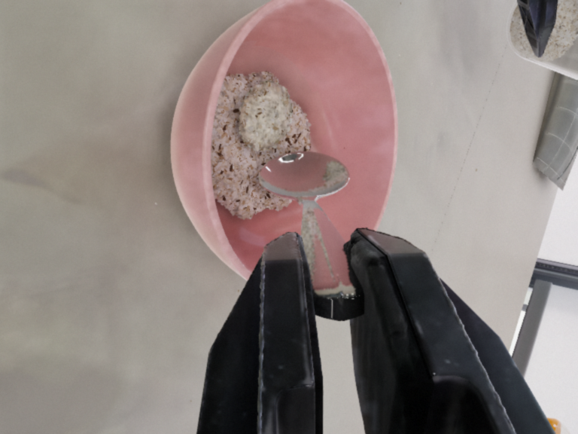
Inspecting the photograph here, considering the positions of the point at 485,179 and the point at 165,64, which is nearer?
the point at 165,64

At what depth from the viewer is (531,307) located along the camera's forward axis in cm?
91.3

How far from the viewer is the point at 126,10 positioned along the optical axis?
0.624 feet

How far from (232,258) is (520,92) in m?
0.535

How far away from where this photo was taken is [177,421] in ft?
0.802

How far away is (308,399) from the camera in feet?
0.177

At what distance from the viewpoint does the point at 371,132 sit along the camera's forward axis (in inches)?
10.24

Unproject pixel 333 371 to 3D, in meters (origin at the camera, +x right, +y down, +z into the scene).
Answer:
(0.034, 0.118, 0.352)

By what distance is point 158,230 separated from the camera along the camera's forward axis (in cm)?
21.8

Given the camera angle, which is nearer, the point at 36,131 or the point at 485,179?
the point at 36,131

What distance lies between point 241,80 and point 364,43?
63mm

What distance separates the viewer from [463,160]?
476mm

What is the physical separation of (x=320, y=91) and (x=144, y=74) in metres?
0.098

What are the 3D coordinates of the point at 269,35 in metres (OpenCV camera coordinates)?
(-0.009, -0.086, 0.219)

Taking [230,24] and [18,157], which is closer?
[18,157]

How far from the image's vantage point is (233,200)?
233 mm

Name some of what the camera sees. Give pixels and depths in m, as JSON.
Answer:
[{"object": "silver spoon", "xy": [287, 171], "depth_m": 0.234}]

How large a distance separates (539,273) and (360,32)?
923mm
